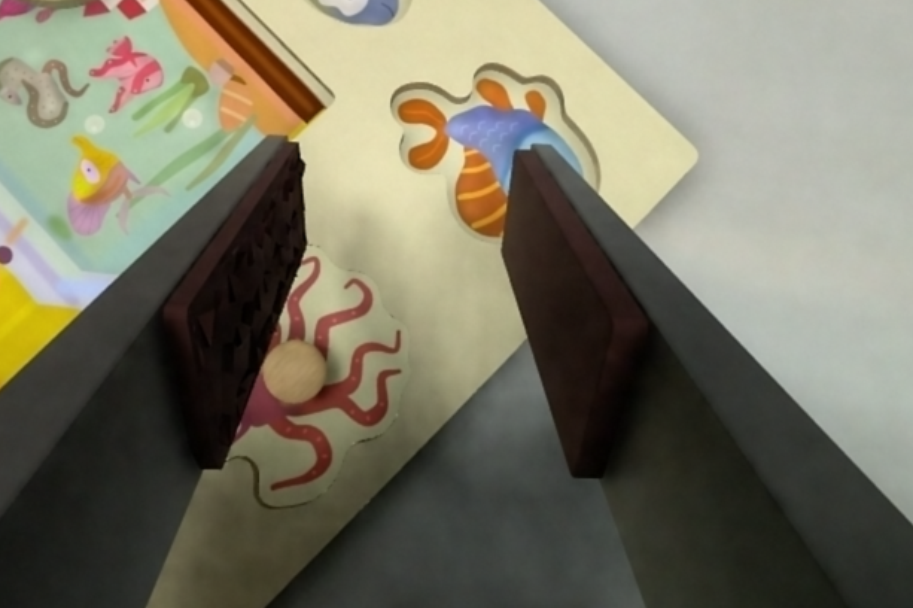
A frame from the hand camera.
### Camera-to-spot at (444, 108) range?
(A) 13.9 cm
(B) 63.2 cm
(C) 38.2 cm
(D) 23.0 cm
A

